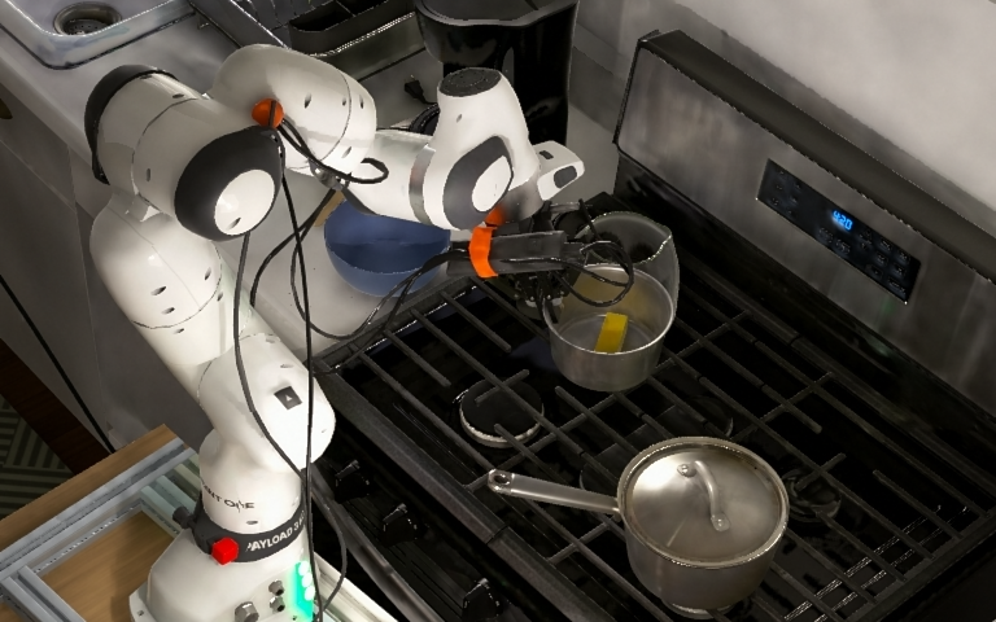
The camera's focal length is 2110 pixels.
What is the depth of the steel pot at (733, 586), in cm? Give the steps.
Actual span ≈ 20.1 cm
Edges: (704, 442), (704, 608)
Apparent span = 608 − 442 = 166 px
Depth = focal length × actual span / apparent span = 2110 × 20.1 / 166 = 255.5 cm
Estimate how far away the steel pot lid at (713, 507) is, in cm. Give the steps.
Actual span ≈ 18.3 cm
Edges: (625, 507), (785, 507)
Apparent span = 785 − 625 = 160 px
Depth = focal length × actual span / apparent span = 2110 × 18.3 / 160 = 241.3 cm
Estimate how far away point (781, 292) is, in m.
2.79
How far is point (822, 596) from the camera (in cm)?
249.7
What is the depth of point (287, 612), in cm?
241.5
